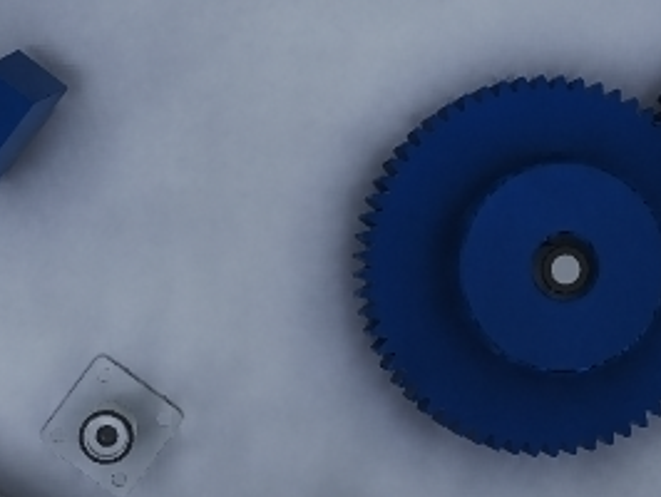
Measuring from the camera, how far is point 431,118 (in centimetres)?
23.2

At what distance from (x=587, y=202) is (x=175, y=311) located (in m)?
0.070

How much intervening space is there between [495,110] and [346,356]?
4.8 cm

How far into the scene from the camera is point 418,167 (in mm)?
231

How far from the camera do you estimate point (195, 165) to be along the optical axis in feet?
0.780

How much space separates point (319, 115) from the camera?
0.787 ft

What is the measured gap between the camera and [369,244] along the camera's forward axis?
23.6 cm

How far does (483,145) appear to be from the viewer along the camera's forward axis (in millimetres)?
233

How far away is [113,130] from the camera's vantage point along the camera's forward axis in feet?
0.776

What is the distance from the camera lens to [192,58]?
9.37 inches

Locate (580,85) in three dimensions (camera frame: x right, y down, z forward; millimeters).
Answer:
(41, -26, 234)

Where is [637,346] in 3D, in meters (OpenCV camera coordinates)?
(0.051, 0.016, 0.235)

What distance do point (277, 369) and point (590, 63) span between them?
2.92 inches

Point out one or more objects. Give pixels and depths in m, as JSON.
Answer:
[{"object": "blue block", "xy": [8, 85], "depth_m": 0.209}]

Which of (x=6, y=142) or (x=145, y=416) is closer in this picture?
(x=6, y=142)

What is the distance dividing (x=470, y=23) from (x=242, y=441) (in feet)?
0.263
